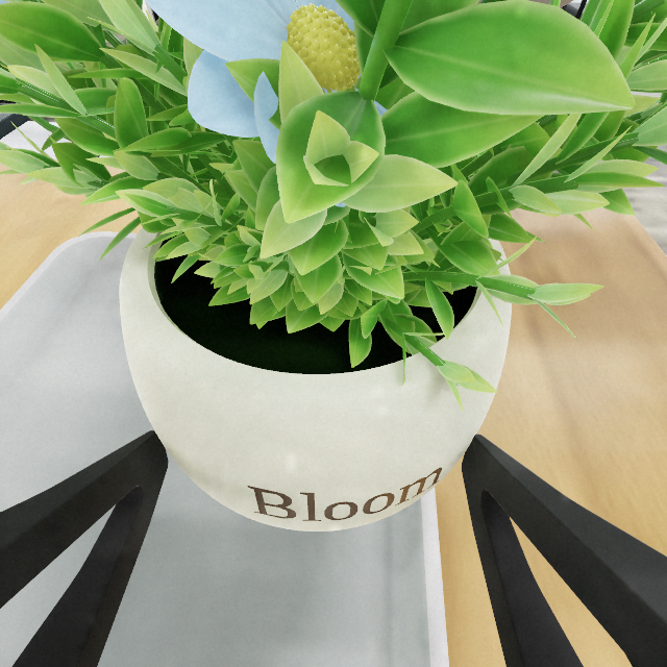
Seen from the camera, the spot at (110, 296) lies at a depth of 27.5 cm.
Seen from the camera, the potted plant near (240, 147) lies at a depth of 5.1 cm.
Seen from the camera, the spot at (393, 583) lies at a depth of 16.0 cm.
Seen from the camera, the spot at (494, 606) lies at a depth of 8.9 cm.
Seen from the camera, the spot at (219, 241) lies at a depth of 8.0 cm.
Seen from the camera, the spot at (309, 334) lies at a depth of 9.3 cm.
